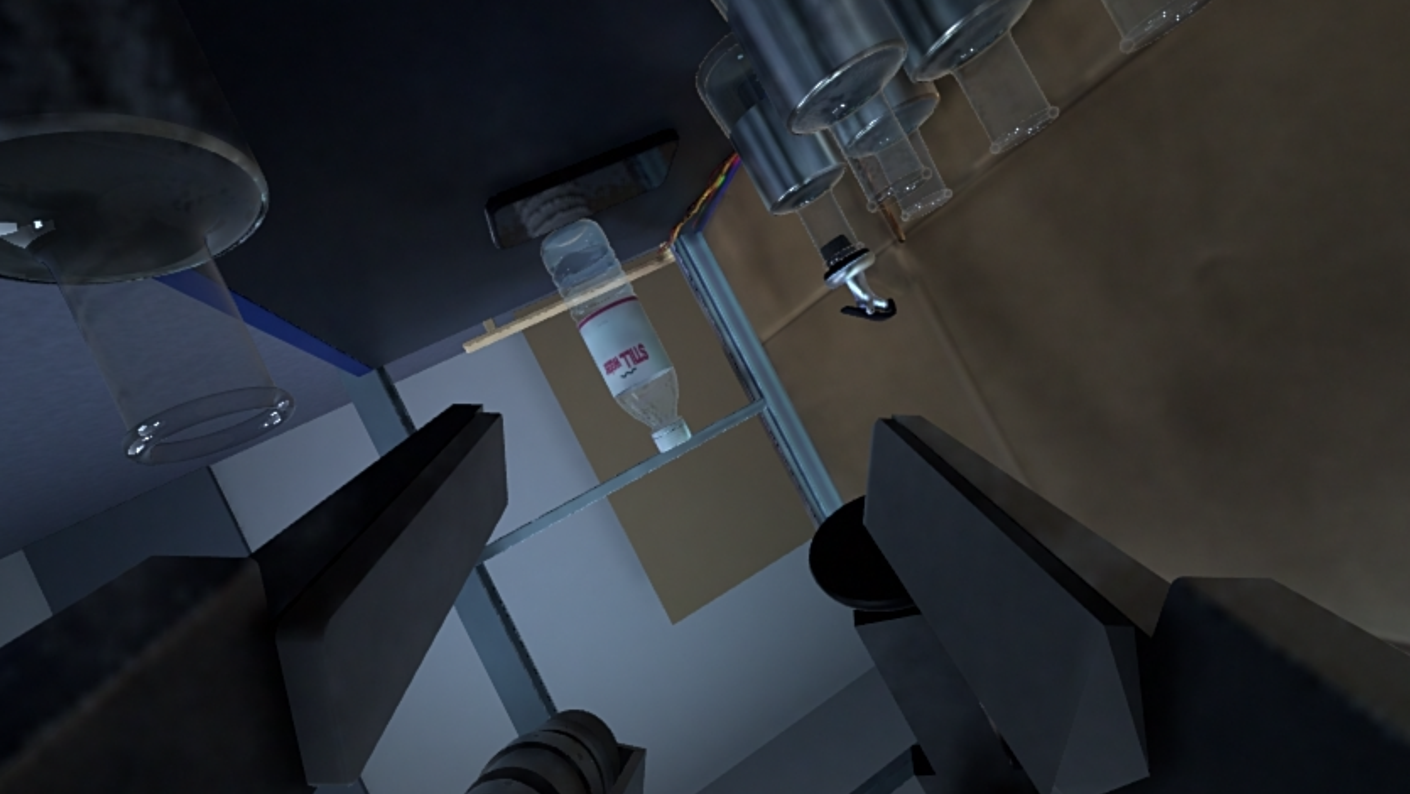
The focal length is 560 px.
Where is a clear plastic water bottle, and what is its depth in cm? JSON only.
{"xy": [654, 377], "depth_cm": 48.0}
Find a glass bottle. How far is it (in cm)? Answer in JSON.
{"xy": [53, 117], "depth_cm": 9.1}
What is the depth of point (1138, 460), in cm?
31.4
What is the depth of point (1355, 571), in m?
0.24
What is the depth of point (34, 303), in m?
1.33
